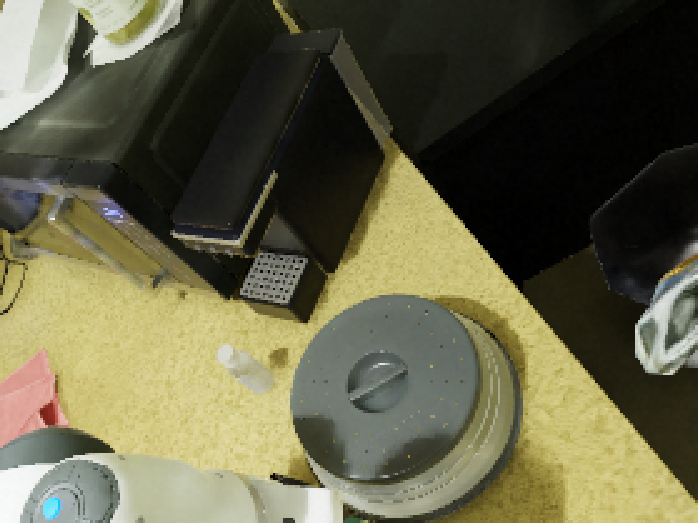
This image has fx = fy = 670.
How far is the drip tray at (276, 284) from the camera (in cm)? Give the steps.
Actual size ≈ 10.2 cm
Edges: (250, 270), (318, 300)
Apparent size = √((318 - 250)² + (300 - 270)²) = 74 px
Depth = focal length × actual size / apparent size = 670 × 10.2 / 74 = 92.4 cm
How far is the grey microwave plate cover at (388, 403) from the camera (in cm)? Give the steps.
Actual size ≈ 24.8 cm
Edges: (300, 359), (507, 463)
Apparent size = √((507 - 300)² + (463 - 359)²) = 232 px
Depth = focal length × actual size / apparent size = 670 × 24.8 / 232 = 71.6 cm
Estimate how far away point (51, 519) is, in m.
0.383
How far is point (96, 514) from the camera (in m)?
0.371
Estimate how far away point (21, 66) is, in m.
0.899
